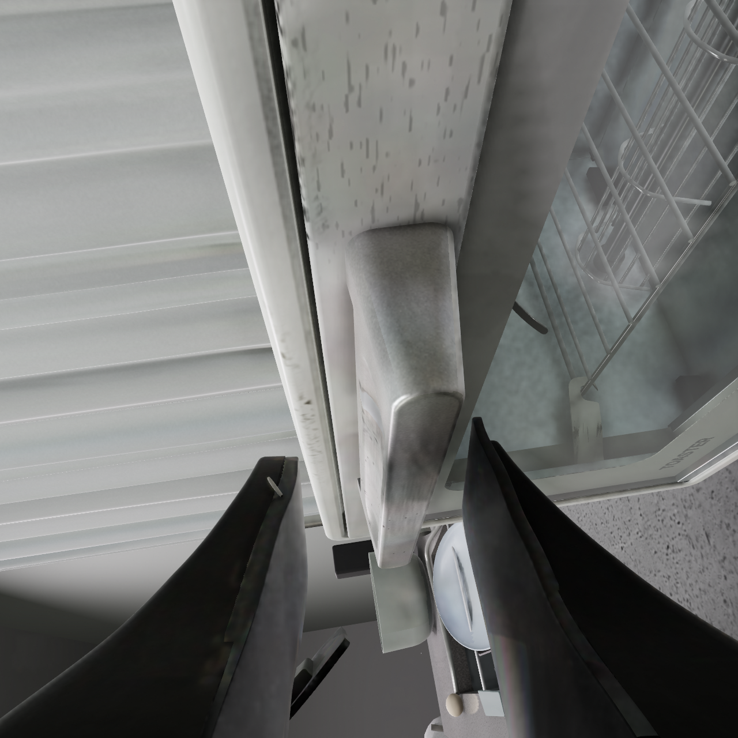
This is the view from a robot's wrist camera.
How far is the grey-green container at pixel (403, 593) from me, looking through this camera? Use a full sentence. In this image, the depth of the grey-green container at pixel (403, 593) is roughly 160.8 centimetres.
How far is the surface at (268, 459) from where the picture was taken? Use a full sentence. Relative to the camera, the surface at (268, 459) sits at a depth of 11.0 centimetres.
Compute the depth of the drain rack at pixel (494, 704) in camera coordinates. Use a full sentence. From the viewpoint of this photo, the drain rack at pixel (494, 704) is 93.9 centimetres away.
